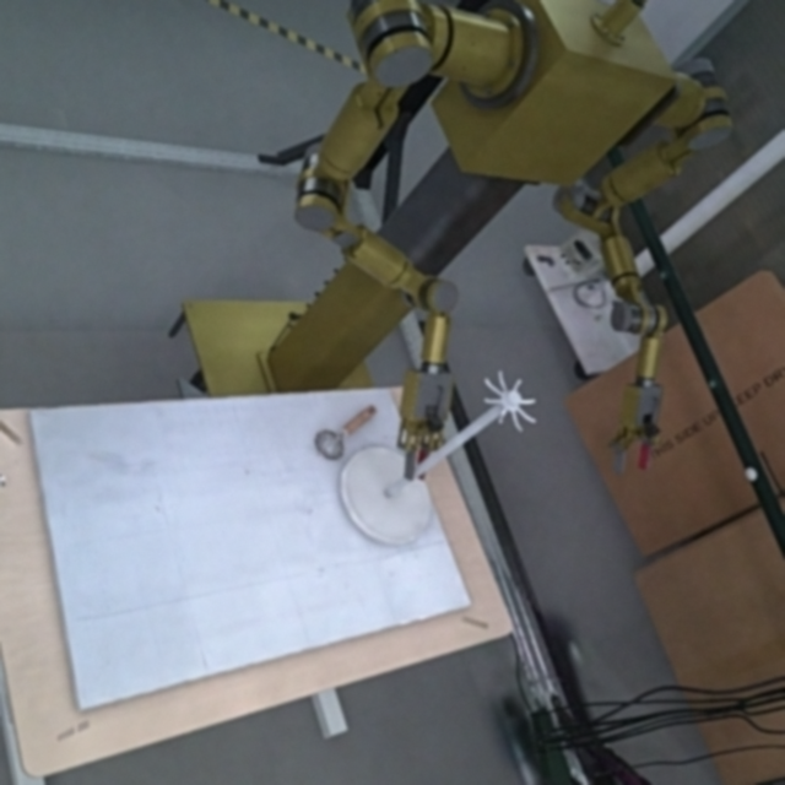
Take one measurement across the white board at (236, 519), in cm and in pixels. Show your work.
Real span: about 50.7 cm
Opposite edges: (205, 400), (274, 658)
Span in pixels = sqrt((274 - 205)^2 + (658 - 400)^2) = 267 px
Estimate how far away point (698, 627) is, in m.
2.924
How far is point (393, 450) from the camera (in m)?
1.971
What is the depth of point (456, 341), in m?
3.252
